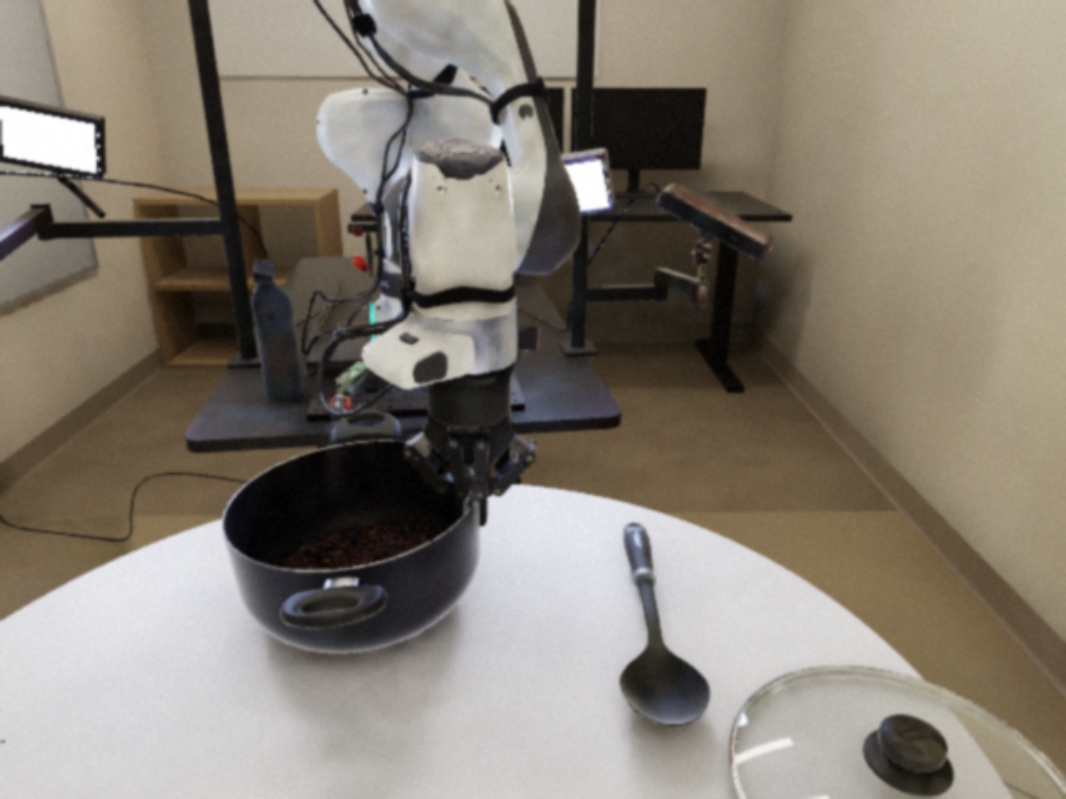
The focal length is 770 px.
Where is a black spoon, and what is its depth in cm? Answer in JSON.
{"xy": [645, 689], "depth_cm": 66.5}
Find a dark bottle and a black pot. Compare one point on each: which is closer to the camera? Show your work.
Dark bottle: at (265, 305), depth: about 106.7 cm
Black pot: at (278, 530), depth: about 83.3 cm
Comparison: 83.3 < 106.7
Closer to the camera: black pot
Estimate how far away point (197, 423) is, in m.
1.06
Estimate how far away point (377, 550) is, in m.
0.83
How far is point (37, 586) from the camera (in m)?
2.00
